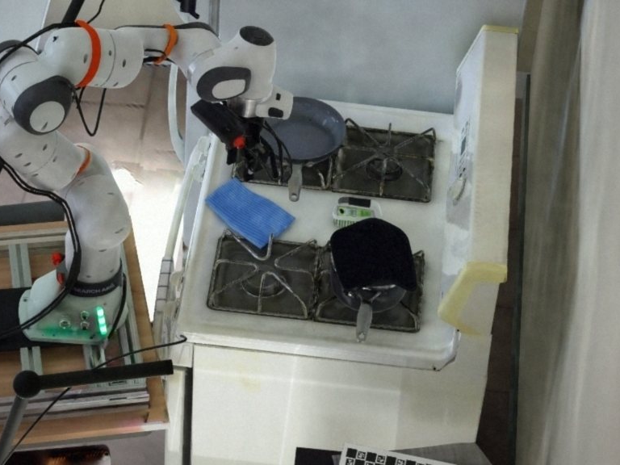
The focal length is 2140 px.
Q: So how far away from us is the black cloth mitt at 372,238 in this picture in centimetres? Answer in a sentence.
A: The scene depth at the black cloth mitt at 372,238 is 434 centimeters.
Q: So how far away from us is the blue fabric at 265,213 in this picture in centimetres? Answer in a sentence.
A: The scene depth at the blue fabric at 265,213 is 462 centimeters.
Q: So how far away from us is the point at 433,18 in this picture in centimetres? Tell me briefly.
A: The scene depth at the point at 433,18 is 474 centimeters.
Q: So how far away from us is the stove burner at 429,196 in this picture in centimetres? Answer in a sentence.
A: The scene depth at the stove burner at 429,196 is 468 centimeters.
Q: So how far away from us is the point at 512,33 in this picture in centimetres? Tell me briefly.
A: The scene depth at the point at 512,33 is 468 centimeters.
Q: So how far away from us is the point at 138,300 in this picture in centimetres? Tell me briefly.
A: The scene depth at the point at 138,300 is 457 centimeters.
